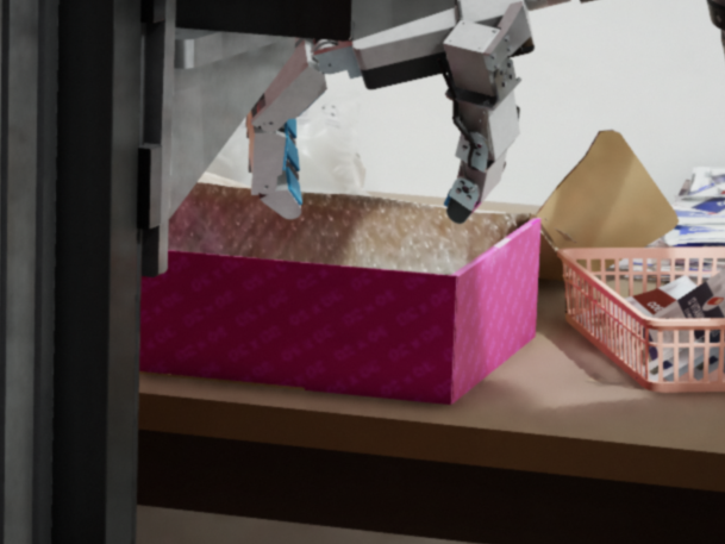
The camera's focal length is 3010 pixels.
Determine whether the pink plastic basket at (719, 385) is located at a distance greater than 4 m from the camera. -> nope
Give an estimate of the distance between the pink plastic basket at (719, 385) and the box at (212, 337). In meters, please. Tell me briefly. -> They're about 0.33 m apart.
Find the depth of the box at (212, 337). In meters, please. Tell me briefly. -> Looks like 1.94 m.
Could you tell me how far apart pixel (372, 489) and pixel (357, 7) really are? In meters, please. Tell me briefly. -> 0.46 m
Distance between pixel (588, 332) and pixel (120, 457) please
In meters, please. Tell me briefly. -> 0.61 m
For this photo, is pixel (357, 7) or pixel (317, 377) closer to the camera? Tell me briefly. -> Pixel (357, 7) is the nearer one.
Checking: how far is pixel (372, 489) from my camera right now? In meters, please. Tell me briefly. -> Its depth is about 1.94 m.
